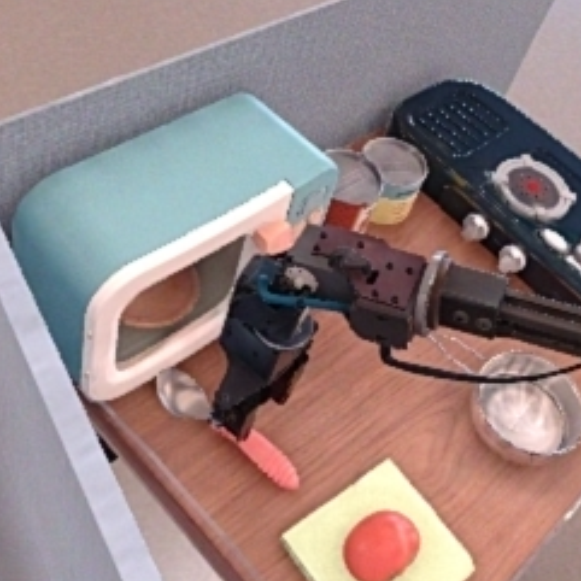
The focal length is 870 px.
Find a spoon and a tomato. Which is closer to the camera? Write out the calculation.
Spoon: at (184, 398), depth ≈ 67.1 cm
Tomato: at (374, 541), depth ≈ 60.6 cm
Compare the depths: 60.6 < 67.1
Closer: tomato
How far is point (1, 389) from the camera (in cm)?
55.1
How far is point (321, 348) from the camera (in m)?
0.738
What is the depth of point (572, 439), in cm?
72.2
